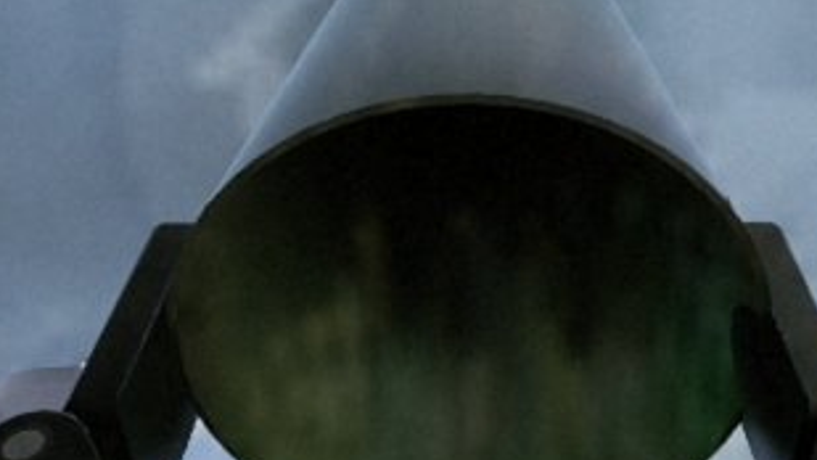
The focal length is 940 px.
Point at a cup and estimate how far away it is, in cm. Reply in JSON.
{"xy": [382, 363], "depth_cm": 16.1}
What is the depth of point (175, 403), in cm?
11.9
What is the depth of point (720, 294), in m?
0.13
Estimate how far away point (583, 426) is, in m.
0.15
